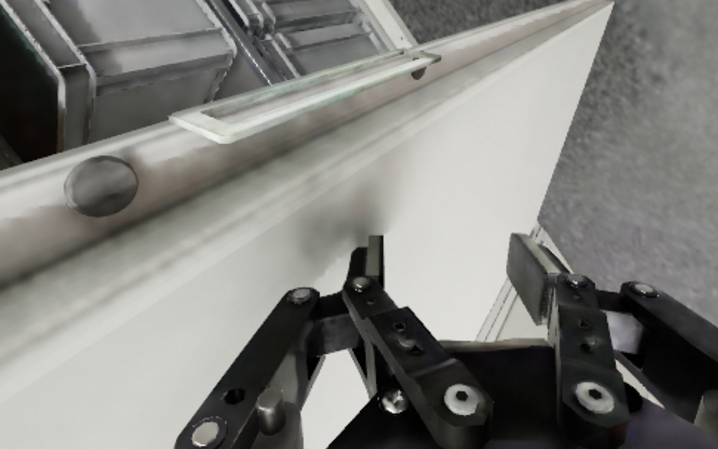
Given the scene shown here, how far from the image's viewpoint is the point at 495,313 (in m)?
0.89

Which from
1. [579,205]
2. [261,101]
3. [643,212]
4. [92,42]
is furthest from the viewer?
[579,205]

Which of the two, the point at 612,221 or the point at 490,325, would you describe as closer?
the point at 490,325

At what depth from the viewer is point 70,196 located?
84 millimetres

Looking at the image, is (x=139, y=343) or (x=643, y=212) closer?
(x=139, y=343)

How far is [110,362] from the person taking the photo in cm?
8.8

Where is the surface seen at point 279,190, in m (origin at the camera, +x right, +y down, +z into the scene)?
(-0.023, -0.011, 0.114)

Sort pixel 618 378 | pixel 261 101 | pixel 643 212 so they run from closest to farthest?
pixel 618 378 < pixel 261 101 < pixel 643 212

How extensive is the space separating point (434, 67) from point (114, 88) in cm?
66.4

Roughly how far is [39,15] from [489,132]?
70.4cm

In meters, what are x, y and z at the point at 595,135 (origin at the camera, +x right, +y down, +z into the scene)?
(0.638, -0.239, 0.939)

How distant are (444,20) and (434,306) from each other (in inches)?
38.28

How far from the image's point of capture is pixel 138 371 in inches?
3.74

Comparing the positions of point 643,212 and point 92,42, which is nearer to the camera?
point 92,42

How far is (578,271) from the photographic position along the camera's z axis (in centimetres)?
116.4

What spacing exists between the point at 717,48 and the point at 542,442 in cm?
106.1

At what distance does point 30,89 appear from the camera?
2.367 ft

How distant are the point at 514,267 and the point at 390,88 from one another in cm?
9.9

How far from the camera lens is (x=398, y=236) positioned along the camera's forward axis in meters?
0.20

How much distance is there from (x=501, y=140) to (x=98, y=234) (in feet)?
1.00

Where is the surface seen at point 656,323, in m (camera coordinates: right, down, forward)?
(0.084, 0.028, 0.100)

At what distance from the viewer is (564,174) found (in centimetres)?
103.8

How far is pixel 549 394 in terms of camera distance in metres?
0.08
